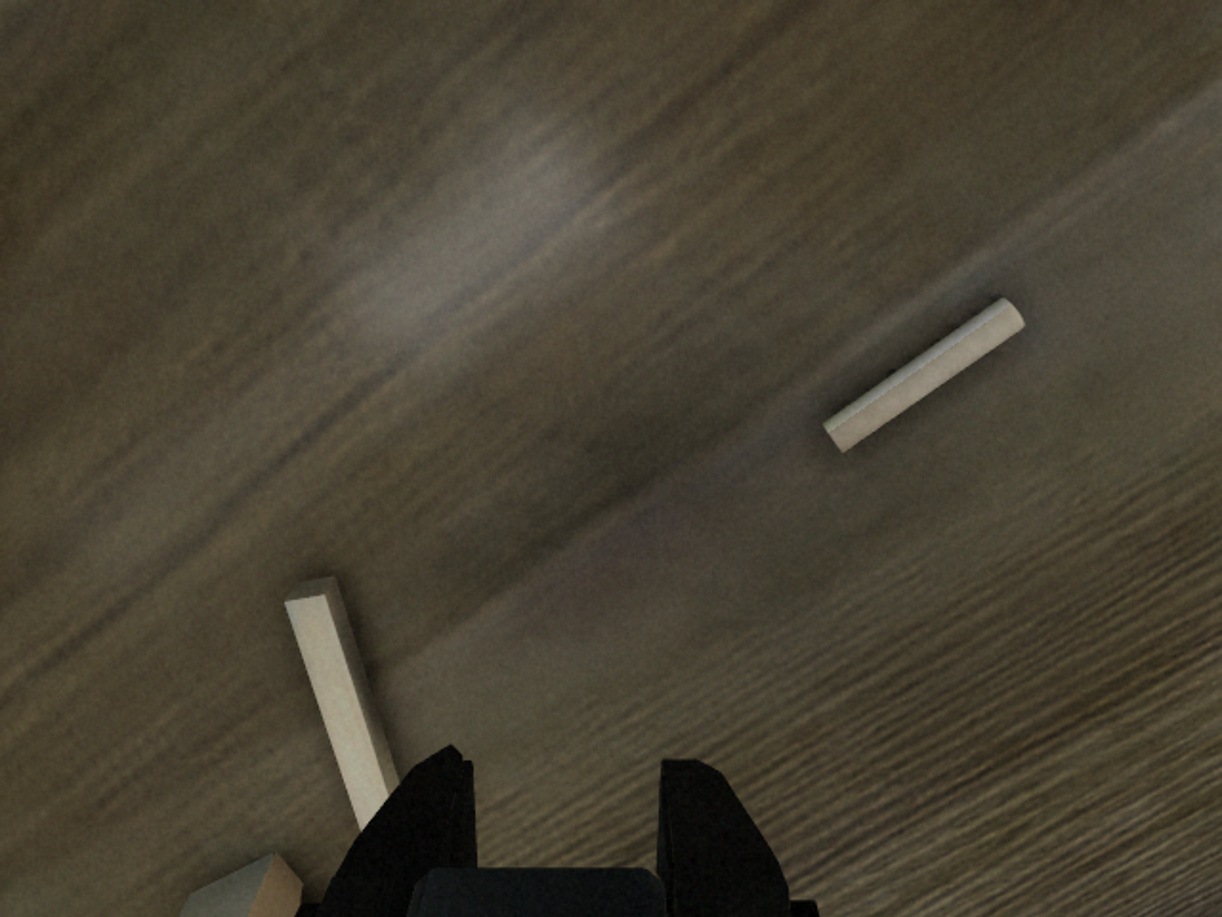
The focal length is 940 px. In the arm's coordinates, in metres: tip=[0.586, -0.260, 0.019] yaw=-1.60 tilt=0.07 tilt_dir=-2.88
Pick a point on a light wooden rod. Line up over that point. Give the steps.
Light wooden rod: at (909, 390)
Spot straight below the gripper: (574, 626)
Error right in the picture ≈ 0.075 m
Error up in the picture ≈ 0.063 m
Picture right, in the arm's axes = (cos(yaw), sin(yaw)) = (cos(-1.60), sin(-1.60)) = (-0.029, -1.000)
Picture up, in the arm's axes = (-sin(yaw), cos(yaw)) = (1.000, -0.029)
Move = error right × picture right + error up × picture up = 0.075 × (-0.029, -1.000) + 0.063 × (1.000, -0.029) = (0.061, -0.077) m
New position = tip + move = (0.586, -0.260) + (0.061, -0.077) = (0.647, -0.337) m
Length of the move = √(0.061² + (-0.077)²) = 0.098 m
Lined up already (within 0.02 m)? 0.098 ≥ 0.02, so no
